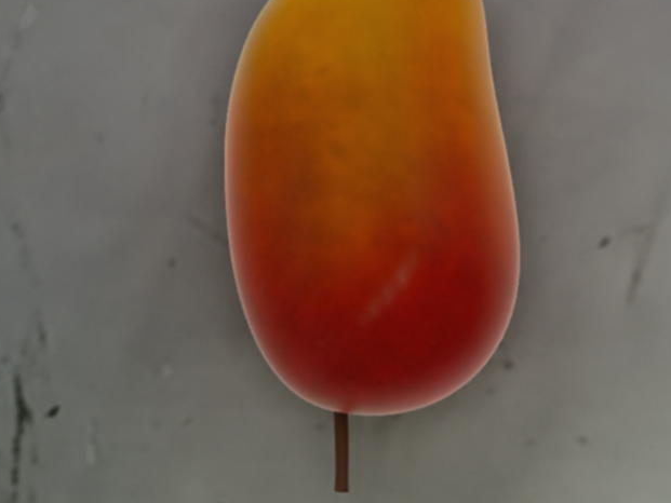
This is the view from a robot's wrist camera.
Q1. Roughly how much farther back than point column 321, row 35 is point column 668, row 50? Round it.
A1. In this image, point column 668, row 50 is behind point column 321, row 35 by roughly 4 cm.

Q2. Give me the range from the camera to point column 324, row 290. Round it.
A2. From the lens, point column 324, row 290 is about 13 cm away.

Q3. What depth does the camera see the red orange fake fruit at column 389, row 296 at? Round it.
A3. Along the camera's viewing axis, the red orange fake fruit at column 389, row 296 is 13 cm out.

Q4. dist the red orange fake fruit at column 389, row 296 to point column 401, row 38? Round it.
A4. A straight line from the red orange fake fruit at column 389, row 296 to point column 401, row 38 would be 4 cm long.

